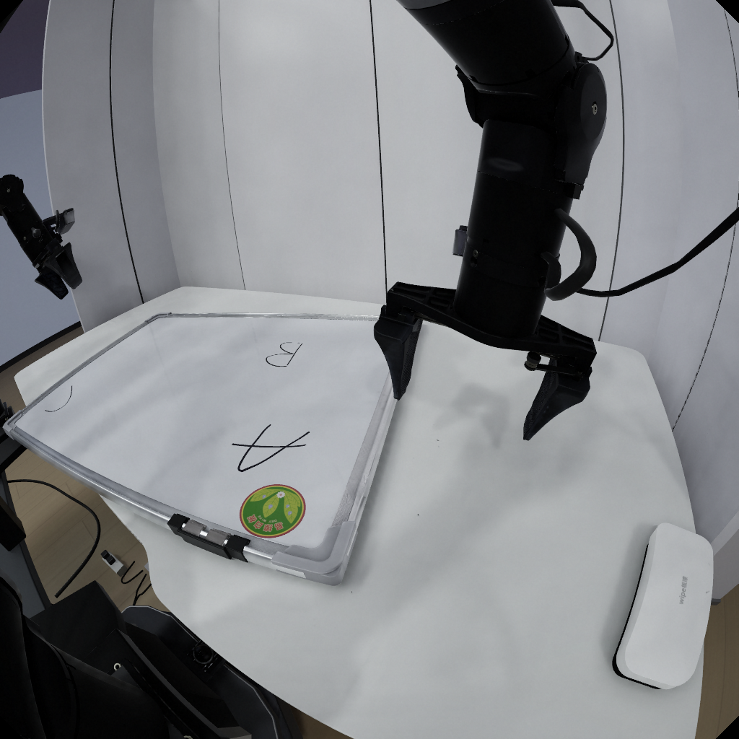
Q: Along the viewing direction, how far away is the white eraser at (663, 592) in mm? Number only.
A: 135
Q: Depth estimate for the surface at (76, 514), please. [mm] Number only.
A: 1050
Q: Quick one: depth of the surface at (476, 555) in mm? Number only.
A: 222
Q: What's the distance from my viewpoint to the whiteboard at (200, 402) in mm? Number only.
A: 389
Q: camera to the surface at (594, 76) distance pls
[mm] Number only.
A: 98
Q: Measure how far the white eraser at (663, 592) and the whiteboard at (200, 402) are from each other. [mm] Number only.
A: 482
